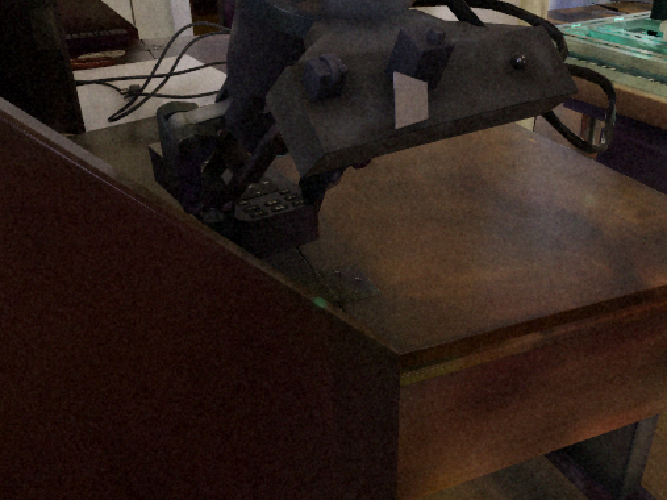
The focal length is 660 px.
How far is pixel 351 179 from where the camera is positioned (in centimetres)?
59.6

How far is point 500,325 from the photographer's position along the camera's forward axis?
0.399 meters

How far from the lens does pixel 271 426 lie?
1.082ft

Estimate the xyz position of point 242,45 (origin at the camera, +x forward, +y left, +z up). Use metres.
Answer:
(0.296, 0.042, 0.093)

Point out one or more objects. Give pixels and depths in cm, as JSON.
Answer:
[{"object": "black cable", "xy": [132, 95], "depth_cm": 74.6}]

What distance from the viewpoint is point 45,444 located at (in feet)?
0.929

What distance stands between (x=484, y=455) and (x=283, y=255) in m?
0.195

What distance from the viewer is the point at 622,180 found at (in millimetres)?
598

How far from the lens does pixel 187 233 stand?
264 millimetres

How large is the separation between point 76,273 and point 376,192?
0.351 metres

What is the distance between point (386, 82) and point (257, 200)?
18.1 cm

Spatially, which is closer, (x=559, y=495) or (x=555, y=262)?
(x=555, y=262)

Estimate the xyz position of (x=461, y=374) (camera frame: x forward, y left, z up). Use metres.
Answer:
(0.402, -0.078, -0.076)

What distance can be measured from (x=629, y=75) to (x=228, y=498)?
2.394 feet

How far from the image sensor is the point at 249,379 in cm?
31.0

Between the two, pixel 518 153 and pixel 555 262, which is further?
pixel 518 153

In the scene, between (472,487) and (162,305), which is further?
(472,487)

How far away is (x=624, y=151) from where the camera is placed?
862mm
